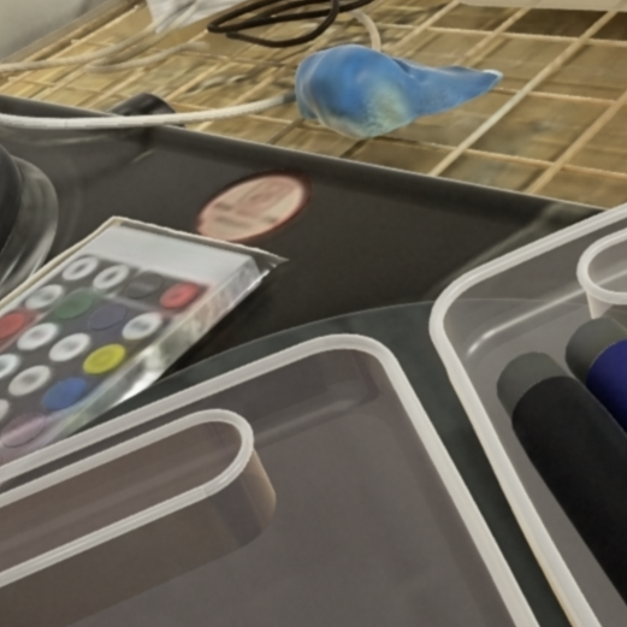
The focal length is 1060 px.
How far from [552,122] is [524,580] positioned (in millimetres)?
233

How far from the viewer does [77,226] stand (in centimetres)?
27.1

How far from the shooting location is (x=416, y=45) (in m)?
0.419

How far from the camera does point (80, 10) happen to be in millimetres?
572

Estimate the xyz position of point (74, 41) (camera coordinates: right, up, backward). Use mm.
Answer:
(-111, 126, -494)

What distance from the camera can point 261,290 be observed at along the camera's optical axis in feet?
0.729

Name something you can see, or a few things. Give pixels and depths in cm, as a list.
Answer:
- wire rack (623,104): 29.4 cm

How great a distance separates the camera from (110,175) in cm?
28.9

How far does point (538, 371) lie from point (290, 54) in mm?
336

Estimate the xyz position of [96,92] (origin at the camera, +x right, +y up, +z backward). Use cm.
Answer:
(-8.7, 9.0, -43.2)

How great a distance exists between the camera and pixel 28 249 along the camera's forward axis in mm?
264

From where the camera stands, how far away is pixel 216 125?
0.415 metres

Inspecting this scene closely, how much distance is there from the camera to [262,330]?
0.211 m

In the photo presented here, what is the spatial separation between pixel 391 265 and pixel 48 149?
14.3cm
